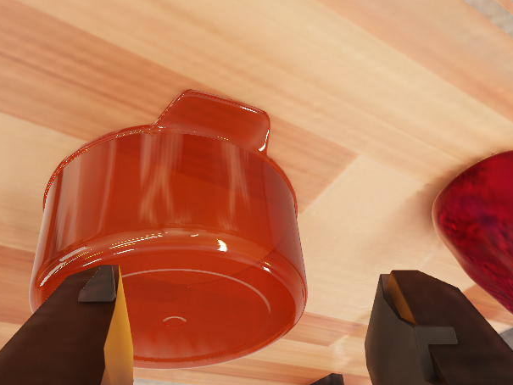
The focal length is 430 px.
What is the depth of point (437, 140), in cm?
13.0
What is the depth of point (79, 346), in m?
0.066
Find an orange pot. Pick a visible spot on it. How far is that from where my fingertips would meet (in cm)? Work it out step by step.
Where the fingertips would meet: pixel (252, 314), depth ≈ 9.1 cm
Orange pot: pixel (112, 200), depth ≈ 10.3 cm
Ahead = object depth − fingertip depth = 10.3 − 9.1 = 1.2 cm
Right of the fingertips ≈ -3.3 cm
Down from the fingertips ≈ -2.5 cm
Distance = √(ahead² + right² + down²) = √(1.2² + (-3.3)² + (-2.5)²) = 4.3 cm
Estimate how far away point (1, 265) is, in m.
0.162
